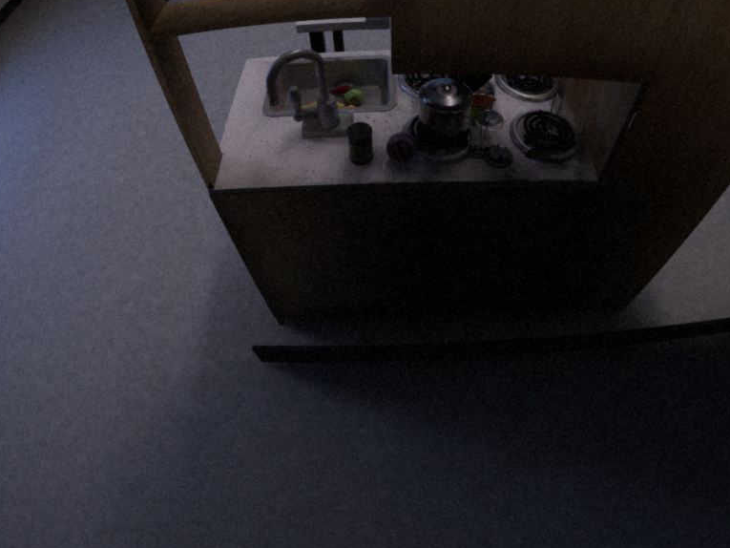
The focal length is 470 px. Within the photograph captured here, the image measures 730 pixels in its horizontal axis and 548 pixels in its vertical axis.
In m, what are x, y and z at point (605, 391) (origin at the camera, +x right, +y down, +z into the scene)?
(0.651, 0.333, 1.152)

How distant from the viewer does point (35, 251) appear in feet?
4.903

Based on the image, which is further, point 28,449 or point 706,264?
point 706,264

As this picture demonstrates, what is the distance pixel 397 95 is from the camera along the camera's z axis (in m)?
0.871

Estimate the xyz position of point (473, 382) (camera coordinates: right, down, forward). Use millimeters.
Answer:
(283, 288, 1201)

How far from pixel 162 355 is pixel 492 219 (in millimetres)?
996

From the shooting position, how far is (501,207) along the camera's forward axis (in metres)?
0.815

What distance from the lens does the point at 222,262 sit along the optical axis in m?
1.425

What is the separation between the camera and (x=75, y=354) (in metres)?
1.292

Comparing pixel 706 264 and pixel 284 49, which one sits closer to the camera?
pixel 706 264

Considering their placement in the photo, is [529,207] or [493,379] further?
[493,379]

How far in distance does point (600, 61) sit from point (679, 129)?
0.738ft

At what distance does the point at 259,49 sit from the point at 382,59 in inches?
51.21

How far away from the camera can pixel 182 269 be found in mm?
1420

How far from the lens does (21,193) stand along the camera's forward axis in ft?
5.411

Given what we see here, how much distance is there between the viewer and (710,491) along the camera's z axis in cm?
97.1

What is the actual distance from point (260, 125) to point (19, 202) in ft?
4.881
